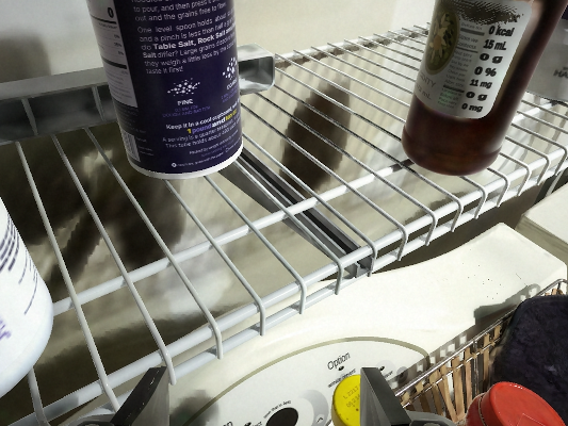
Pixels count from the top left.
Prompt: closer to camera: the bottle seen at (489,38) or the brown basket seen at (435,382)?
Response: The bottle

Prompt: I need to know: is the spot at pixel (236,112) nearer the camera than the spot at pixel (158,205) is?
Response: Yes

Prompt: Please report the distance between the lens and the spot at pixel (279,374). Give it in meters. Round it.
Response: 0.36 metres

Prompt: Length of the straight line joining the bottle seen at (489,38) and the brown basket seen at (435,382), in meters? Round it.
Response: 0.32 metres

Prompt: Say the depth of the spot at pixel (404,413). Give it in meters. Round it.
Response: 0.11 metres

Prompt: In terms of depth, which comes first from the camera: the spot at pixel (124,329) or the spot at pixel (390,353)?
Response: The spot at pixel (390,353)

